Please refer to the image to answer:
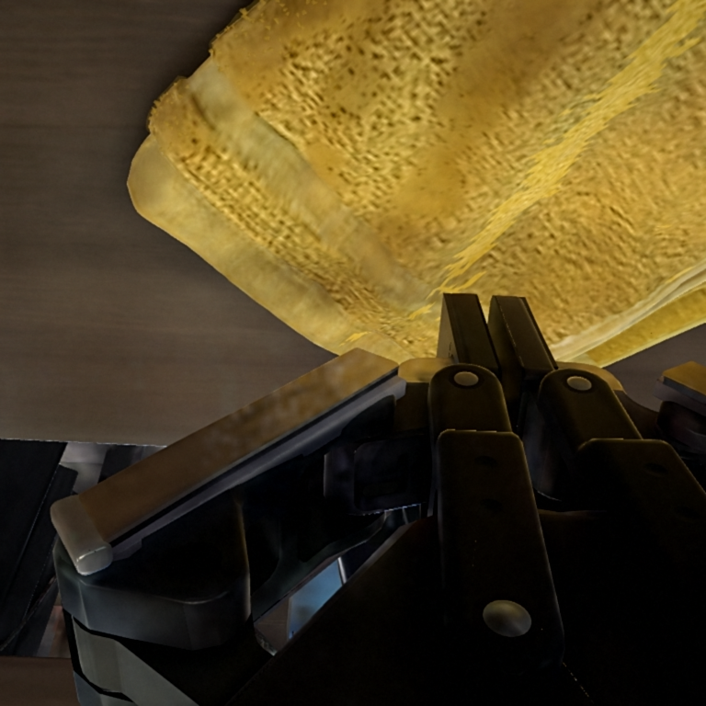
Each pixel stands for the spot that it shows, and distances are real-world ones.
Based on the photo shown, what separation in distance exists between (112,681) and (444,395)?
0.063 meters

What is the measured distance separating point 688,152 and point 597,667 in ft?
0.551

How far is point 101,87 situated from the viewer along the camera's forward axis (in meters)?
0.215

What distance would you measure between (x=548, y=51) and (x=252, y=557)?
5.00 inches

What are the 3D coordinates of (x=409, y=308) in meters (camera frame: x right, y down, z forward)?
(0.018, -0.014, 0.244)

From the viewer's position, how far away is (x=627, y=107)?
197mm

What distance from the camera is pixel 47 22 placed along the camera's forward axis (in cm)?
20.1

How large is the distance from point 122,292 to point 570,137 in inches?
6.42

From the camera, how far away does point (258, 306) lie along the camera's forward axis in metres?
0.278

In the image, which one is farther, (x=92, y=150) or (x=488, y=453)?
(x=92, y=150)

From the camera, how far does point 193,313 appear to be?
0.922 ft

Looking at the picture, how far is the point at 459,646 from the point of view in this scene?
0.245 feet

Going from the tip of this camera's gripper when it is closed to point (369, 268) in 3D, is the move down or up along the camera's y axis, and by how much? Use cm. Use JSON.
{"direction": "up", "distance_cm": 2.1}

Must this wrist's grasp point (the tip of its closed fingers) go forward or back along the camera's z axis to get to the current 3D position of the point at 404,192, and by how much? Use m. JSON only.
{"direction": "forward", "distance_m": 0.039}

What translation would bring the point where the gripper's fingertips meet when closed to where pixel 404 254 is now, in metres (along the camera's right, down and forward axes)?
(-0.013, -0.025, 0.051)

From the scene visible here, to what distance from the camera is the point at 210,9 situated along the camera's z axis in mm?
198

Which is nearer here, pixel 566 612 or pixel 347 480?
pixel 566 612

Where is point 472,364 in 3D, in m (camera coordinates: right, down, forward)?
(0.022, 0.002, 0.139)

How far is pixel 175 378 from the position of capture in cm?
30.9

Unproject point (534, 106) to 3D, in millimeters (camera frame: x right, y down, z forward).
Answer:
(43, -58, 179)

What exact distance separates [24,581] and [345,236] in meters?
1.120

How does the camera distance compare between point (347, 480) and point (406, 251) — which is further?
point (406, 251)

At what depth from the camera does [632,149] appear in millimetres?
208

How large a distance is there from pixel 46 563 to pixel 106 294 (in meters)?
1.078

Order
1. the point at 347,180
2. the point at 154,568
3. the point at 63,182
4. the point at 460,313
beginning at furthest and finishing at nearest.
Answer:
the point at 63,182 → the point at 347,180 → the point at 460,313 → the point at 154,568

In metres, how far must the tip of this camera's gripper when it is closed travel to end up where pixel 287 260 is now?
0.080

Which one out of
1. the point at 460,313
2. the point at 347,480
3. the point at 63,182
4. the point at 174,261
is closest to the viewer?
the point at 347,480
